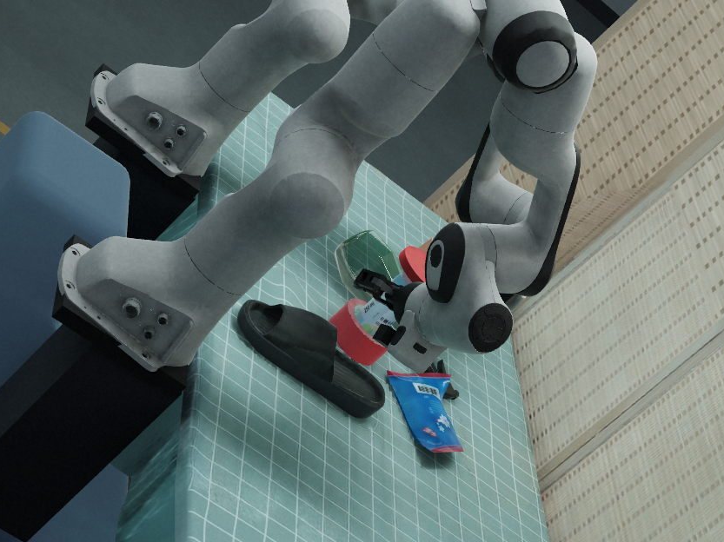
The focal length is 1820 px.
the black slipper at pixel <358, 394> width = 10 centimetres
